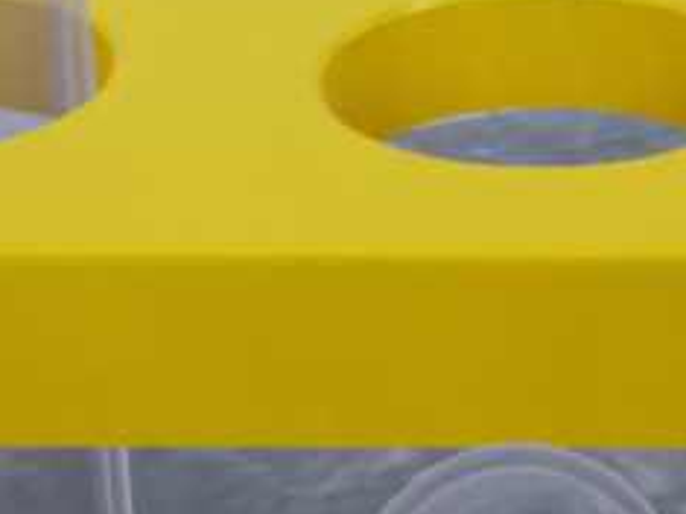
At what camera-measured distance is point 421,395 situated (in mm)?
106

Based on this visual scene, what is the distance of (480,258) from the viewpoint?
10.3cm

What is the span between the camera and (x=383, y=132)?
12.9 cm

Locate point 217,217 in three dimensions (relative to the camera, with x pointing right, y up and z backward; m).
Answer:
(-0.005, 0.002, -0.107)

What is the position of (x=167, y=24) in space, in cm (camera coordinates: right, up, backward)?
(-0.9, 1.2, -12.7)

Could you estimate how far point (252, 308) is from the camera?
105mm

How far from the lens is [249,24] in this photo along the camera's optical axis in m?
0.126

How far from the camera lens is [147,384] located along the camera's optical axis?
0.351 feet

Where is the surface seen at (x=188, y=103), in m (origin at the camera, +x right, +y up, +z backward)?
(-0.007, 0.007, -0.118)

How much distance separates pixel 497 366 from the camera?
105mm

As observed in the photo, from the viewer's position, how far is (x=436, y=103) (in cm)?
13.1

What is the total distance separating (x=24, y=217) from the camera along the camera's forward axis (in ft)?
0.353
